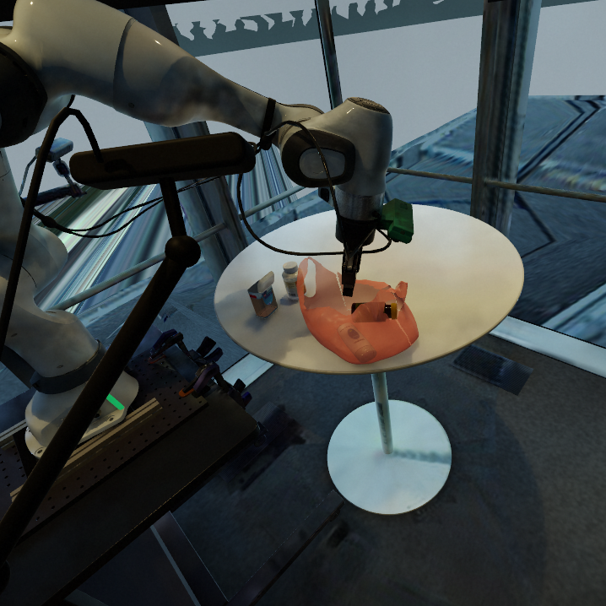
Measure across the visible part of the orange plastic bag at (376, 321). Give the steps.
Real size ≈ 27.1 cm
Endpoints: (299, 301), (418, 333)
Size in the image = √((418 - 299)² + (333 - 301)²) = 123 px
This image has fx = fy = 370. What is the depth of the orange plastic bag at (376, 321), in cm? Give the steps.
Depth = focal length · real size / size in the image = 370 · 27.1 / 123 = 81.5 cm
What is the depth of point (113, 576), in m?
1.314
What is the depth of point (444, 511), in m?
1.561
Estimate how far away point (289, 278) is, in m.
0.981
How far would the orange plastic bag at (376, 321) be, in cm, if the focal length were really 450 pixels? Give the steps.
Depth = focal length · real size / size in the image = 450 · 27.1 / 123 = 99.1 cm
